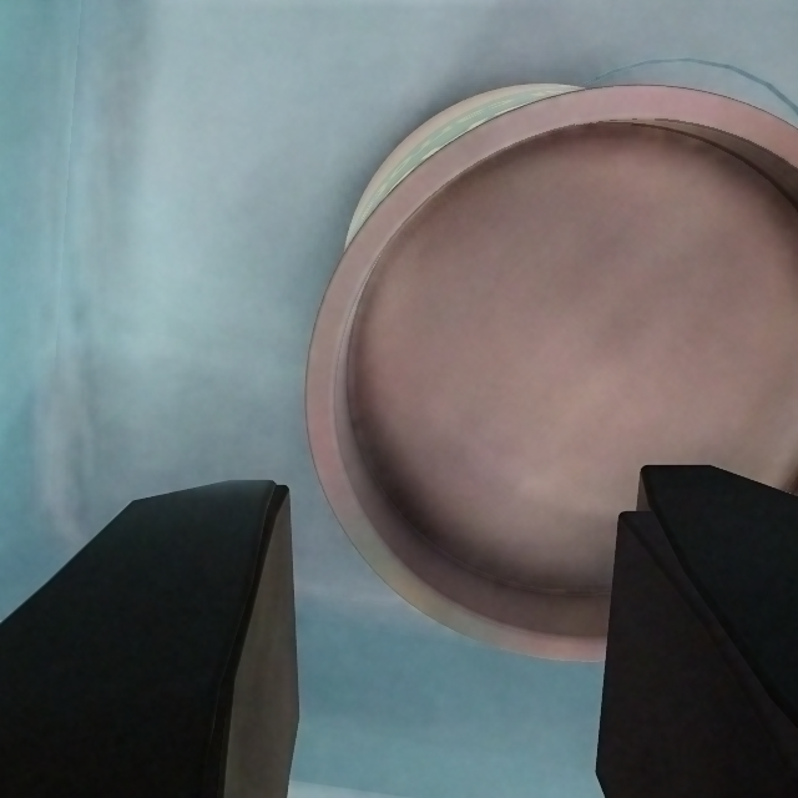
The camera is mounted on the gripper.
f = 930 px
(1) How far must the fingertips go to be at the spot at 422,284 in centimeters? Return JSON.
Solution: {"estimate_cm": 4.4}
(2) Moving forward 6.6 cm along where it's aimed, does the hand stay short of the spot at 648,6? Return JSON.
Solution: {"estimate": true}
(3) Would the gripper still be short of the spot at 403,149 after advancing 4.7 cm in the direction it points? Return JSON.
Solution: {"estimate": true}
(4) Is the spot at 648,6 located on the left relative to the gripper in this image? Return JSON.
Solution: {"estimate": false}
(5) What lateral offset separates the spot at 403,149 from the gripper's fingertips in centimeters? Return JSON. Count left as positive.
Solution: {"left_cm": 0.3}
